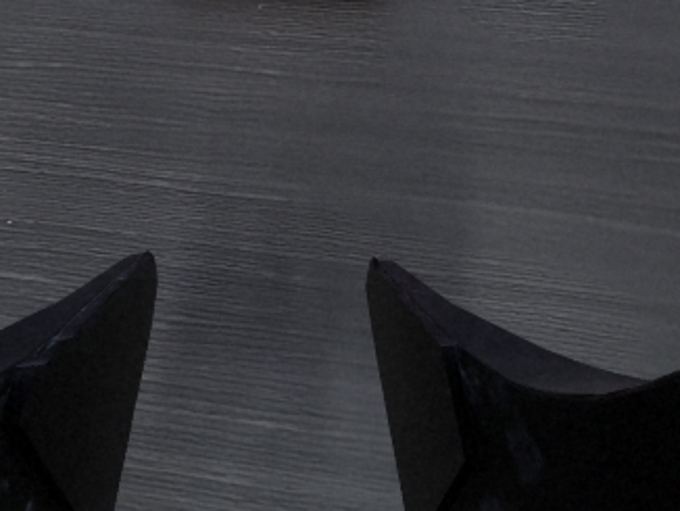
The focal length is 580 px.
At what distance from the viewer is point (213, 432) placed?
0.760 ft

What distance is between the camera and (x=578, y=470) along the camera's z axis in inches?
2.46

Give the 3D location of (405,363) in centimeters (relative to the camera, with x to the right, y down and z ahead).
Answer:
(1.2, 2.0, 11.9)

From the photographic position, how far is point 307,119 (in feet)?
0.851

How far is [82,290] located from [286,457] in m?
0.141

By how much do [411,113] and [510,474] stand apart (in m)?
0.206

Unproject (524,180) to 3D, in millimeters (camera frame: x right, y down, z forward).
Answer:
(78, -34, 260)

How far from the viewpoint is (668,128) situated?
0.883ft

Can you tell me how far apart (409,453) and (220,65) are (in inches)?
7.99

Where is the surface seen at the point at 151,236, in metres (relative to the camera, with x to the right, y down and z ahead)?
(-0.082, -0.009, 0.244)

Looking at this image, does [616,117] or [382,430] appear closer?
[382,430]

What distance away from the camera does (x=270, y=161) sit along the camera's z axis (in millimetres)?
254

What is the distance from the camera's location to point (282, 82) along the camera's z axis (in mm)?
262

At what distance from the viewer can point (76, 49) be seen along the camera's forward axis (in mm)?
259

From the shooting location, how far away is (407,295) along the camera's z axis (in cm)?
12.1

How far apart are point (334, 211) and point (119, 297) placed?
0.477 feet

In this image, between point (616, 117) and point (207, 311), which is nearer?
point (207, 311)

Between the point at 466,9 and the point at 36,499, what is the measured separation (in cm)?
26.6

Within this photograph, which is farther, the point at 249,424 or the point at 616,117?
the point at 616,117

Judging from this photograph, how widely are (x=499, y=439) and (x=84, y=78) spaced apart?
0.819 ft

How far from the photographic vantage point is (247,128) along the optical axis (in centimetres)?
25.7
